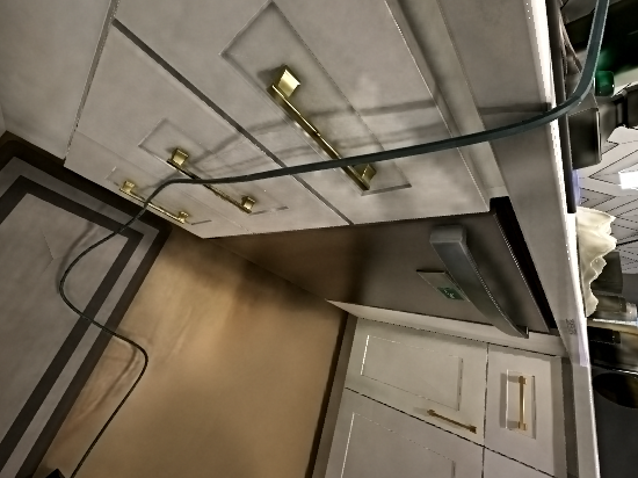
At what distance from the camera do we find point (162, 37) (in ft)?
0.69

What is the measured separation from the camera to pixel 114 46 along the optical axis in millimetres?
229

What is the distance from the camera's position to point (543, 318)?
672 millimetres

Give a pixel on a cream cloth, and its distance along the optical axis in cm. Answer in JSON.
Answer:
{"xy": [589, 221], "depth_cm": 59.4}

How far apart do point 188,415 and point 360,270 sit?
76.4 centimetres

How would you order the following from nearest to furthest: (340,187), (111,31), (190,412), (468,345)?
1. (111,31)
2. (340,187)
3. (190,412)
4. (468,345)

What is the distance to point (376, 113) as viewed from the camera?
23.9 cm

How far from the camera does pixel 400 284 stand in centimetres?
72.6

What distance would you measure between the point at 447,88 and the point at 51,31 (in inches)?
15.54

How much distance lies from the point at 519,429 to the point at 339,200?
3.360ft

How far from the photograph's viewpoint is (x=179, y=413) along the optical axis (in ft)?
2.84

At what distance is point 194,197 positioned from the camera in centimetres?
52.0

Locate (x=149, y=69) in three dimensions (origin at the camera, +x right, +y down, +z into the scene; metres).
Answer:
(-0.167, -0.166, 0.244)

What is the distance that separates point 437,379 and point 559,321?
2.153 feet

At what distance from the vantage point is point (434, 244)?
0.40m

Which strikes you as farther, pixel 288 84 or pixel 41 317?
pixel 41 317

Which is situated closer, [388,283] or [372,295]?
[388,283]

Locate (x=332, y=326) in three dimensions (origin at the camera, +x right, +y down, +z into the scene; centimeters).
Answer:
(5.2, 45.6, 147.8)
